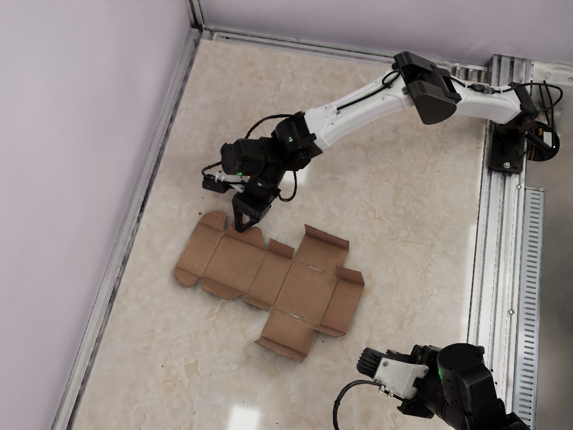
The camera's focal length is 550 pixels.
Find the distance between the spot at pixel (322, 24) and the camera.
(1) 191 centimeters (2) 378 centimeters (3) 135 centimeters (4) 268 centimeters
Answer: 3
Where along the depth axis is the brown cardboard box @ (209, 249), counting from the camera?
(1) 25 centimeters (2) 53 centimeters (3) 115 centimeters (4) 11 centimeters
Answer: 3
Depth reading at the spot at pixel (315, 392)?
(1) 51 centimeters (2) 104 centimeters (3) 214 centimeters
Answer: 2
